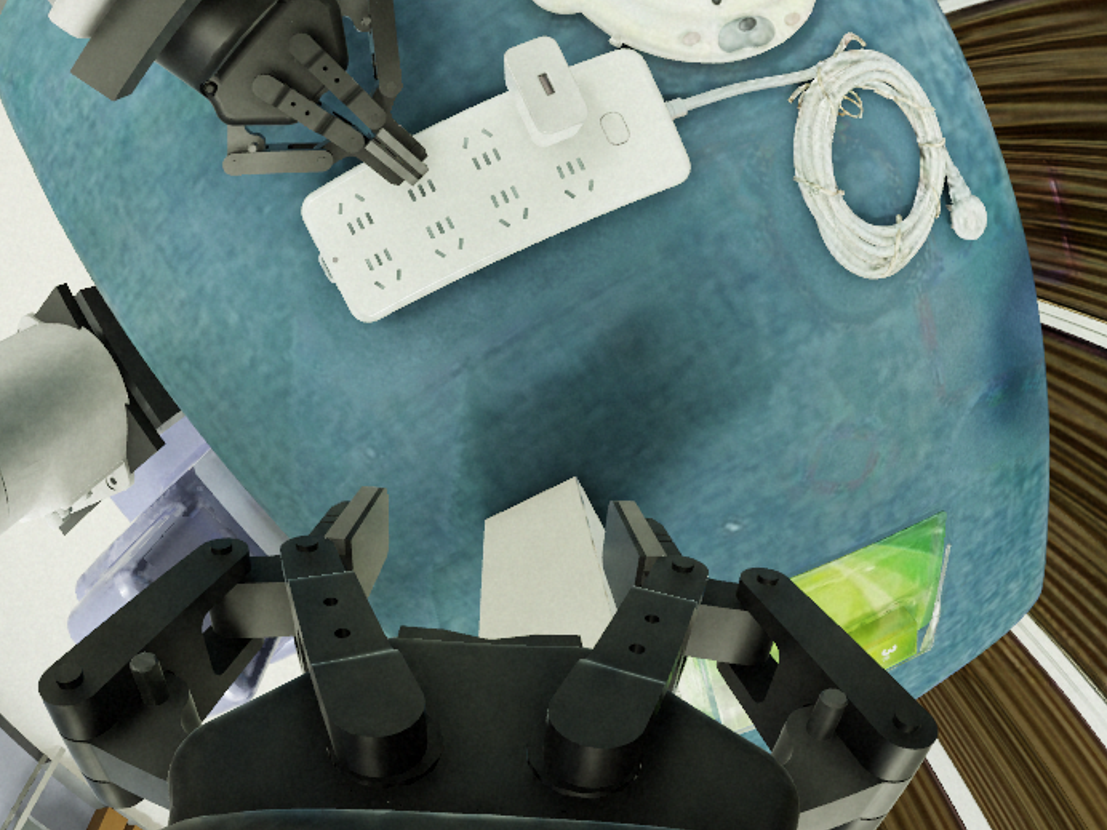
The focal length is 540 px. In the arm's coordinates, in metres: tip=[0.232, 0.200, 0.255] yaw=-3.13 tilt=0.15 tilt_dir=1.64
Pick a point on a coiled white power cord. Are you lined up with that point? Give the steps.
Coiled white power cord: pixel (811, 181)
Spot straight below the gripper: (505, 342)
Gap right in the image ≈ 0.198 m
Gap up in the image ≈ 0.138 m
Image right, in the arm's axes = (cos(yaw), sin(yaw)) = (cos(-3.13), sin(-3.13)) = (-1.000, -0.012)
Image up, in the arm's axes = (-sin(yaw), cos(yaw)) = (0.012, -1.000)
Move = gap right · image right + gap up · image up = 0.198 · (-1.000, -0.012) + 0.138 · (0.012, -1.000) = (-0.196, -0.140) m
New position = tip + move = (0.232, 0.200) + (-0.196, -0.140) = (0.036, 0.060) m
Length of the move = √((-0.196)² + (-0.140)²) = 0.241 m
Lined up (within 0.02 m)? 0.241 ≥ 0.02, so no
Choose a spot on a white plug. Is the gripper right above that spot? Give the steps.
White plug: pixel (554, 120)
Spot straight below the gripper: (505, 342)
Gap right in the image ≈ 0.017 m
Gap up in the image ≈ 0.136 m
Image right, in the arm's axes = (cos(yaw), sin(yaw)) = (cos(-3.13), sin(-3.13)) = (-1.000, -0.012)
Image up, in the arm's axes = (-sin(yaw), cos(yaw)) = (0.012, -1.000)
Move = gap right · image right + gap up · image up = 0.017 · (-1.000, -0.012) + 0.136 · (0.012, -1.000) = (-0.015, -0.136) m
New position = tip + move = (0.232, 0.200) + (-0.015, -0.136) = (0.217, 0.064) m
Length of the move = √((-0.015)² + (-0.136)²) = 0.137 m
Lined up (within 0.02 m)? 0.137 ≥ 0.02, so no
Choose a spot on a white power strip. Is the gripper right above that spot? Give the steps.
White power strip: pixel (471, 175)
Spot straight below the gripper: (505, 342)
Gap right in the image ≈ -0.027 m
Gap up in the image ≈ 0.108 m
Image right, in the arm's axes = (cos(yaw), sin(yaw)) = (cos(-3.13), sin(-3.13)) = (-1.000, -0.012)
Image up, in the arm's axes = (-sin(yaw), cos(yaw)) = (0.012, -1.000)
Move = gap right · image right + gap up · image up = -0.027 · (-1.000, -0.012) + 0.108 · (0.012, -1.000) = (0.028, -0.108) m
New position = tip + move = (0.232, 0.200) + (0.028, -0.108) = (0.260, 0.092) m
Length of the move = √(0.028² + (-0.108)²) = 0.112 m
Lined up (within 0.02 m)? 0.112 ≥ 0.02, so no
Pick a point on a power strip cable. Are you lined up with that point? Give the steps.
Power strip cable: pixel (714, 96)
Spot straight below the gripper: (505, 342)
Gap right in the image ≈ 0.121 m
Gap up in the image ≈ 0.181 m
Image right, in the arm's axes = (cos(yaw), sin(yaw)) = (cos(-3.13), sin(-3.13)) = (-1.000, -0.012)
Image up, in the arm's axes = (-sin(yaw), cos(yaw)) = (0.012, -1.000)
Move = gap right · image right + gap up · image up = 0.121 · (-1.000, -0.012) + 0.181 · (0.012, -1.000) = (-0.119, -0.182) m
New position = tip + move = (0.232, 0.200) + (-0.119, -0.182) = (0.113, 0.018) m
Length of the move = √((-0.119)² + (-0.182)²) = 0.217 m
Lined up (within 0.02 m)? 0.217 ≥ 0.02, so no
